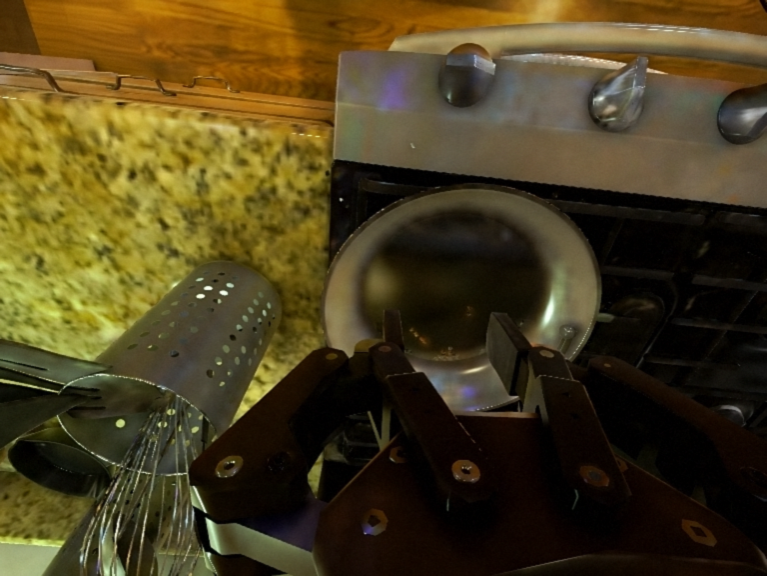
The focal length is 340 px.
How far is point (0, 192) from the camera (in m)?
0.36
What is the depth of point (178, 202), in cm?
35.8
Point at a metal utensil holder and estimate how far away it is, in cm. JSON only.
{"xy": [237, 287], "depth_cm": 35.5}
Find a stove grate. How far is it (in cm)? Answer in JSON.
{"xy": [690, 364], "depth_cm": 41.7}
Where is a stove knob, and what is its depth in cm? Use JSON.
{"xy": [606, 102], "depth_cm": 29.1}
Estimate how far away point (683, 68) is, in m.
1.03
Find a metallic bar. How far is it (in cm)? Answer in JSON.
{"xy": [556, 42], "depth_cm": 33.8}
